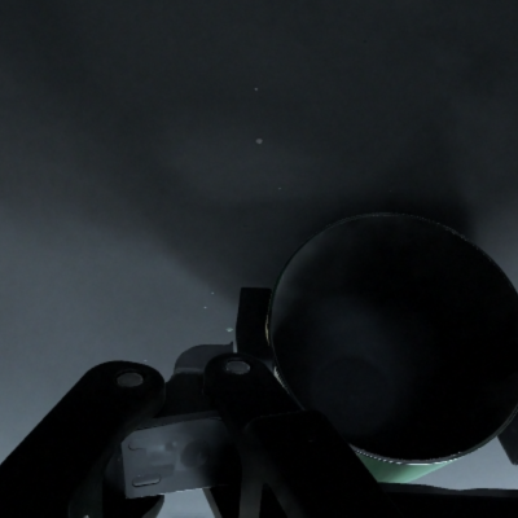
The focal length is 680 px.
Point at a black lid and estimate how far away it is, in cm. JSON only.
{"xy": [407, 323], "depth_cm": 18.3}
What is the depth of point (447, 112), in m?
0.129
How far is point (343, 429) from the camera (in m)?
0.178
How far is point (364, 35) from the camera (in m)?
0.114
